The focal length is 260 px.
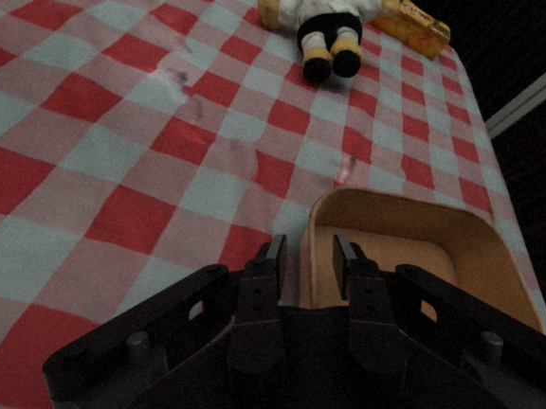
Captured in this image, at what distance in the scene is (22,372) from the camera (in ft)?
0.456

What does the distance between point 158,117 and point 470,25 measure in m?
0.704

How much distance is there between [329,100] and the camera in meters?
0.300

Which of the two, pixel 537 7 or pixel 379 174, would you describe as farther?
pixel 537 7

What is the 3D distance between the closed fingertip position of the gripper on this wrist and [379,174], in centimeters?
15.6

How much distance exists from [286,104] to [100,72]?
16.6cm

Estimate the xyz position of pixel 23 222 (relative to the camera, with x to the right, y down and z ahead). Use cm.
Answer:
(-14.4, 1.0, 17.3)

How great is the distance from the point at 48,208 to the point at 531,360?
0.779 feet

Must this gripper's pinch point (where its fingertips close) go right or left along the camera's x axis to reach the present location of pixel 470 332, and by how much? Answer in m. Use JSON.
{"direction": "right", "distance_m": 0.037}

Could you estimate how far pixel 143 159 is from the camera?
0.688 feet

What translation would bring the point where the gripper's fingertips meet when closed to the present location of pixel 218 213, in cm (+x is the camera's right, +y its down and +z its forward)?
(-6.2, -2.2, 5.0)

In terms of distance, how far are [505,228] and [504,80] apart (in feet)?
1.435

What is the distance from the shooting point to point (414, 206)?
0.601 ft

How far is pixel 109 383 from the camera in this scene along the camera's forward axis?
0.070 m

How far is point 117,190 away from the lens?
0.189 metres

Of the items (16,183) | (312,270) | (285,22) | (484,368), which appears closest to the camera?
(484,368)

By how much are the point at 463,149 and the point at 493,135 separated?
12.60 inches

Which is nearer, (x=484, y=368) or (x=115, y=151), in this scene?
(x=484, y=368)

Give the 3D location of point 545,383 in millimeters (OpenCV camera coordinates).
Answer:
(65, 43, 53)

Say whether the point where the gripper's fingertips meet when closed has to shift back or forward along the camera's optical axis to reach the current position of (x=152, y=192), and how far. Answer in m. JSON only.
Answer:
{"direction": "forward", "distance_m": 0.046}

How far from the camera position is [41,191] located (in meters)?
0.183

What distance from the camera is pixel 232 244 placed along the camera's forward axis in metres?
0.190

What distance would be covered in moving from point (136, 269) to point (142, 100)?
151 mm

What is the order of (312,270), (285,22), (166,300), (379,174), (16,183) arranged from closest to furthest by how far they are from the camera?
(166,300) < (312,270) < (16,183) < (379,174) < (285,22)

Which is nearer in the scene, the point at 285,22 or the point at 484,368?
the point at 484,368

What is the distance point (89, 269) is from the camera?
166mm

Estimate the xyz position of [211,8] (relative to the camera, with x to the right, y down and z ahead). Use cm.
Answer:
(-7.2, -24.5, 33.2)
